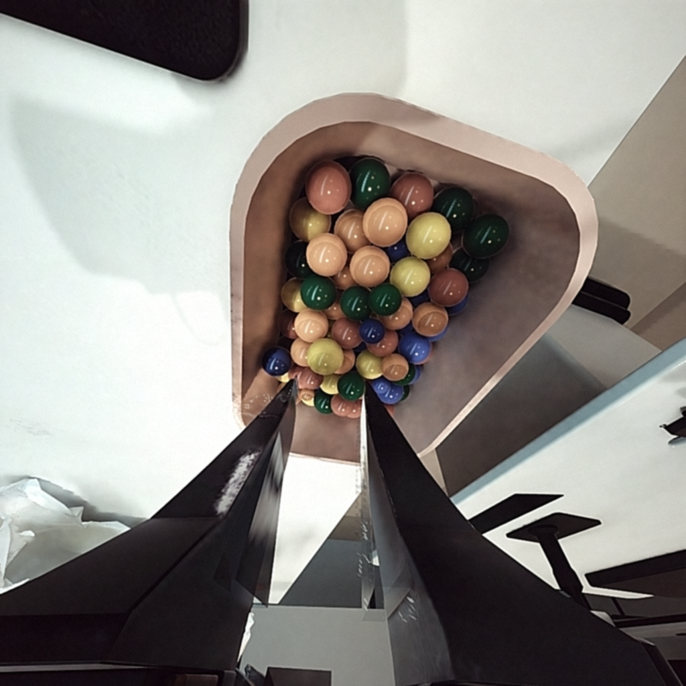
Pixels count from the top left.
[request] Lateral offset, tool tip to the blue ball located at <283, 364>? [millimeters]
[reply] 26 left
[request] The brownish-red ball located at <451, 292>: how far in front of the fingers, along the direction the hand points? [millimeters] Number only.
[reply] 27
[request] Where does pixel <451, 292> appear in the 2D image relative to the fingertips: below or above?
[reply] above
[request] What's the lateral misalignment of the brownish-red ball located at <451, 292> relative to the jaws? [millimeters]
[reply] 52 right
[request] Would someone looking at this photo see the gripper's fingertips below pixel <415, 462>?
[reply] no
